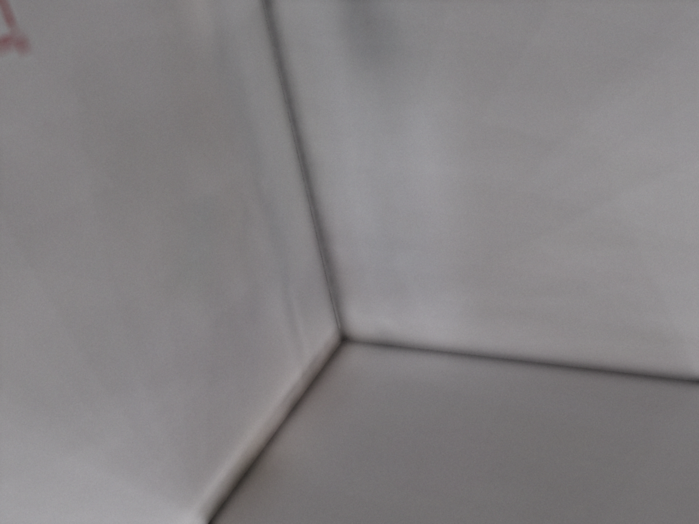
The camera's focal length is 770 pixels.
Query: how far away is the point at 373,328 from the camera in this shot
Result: 0.353 metres
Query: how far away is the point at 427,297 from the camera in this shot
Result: 0.330 metres
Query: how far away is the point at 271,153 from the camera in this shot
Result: 0.300 metres
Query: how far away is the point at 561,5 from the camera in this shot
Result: 0.246 metres
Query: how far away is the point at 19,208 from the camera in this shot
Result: 0.197 metres
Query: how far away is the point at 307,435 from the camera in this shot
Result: 0.309 metres
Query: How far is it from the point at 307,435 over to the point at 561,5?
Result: 0.185 metres
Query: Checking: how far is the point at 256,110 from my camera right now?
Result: 0.290 metres
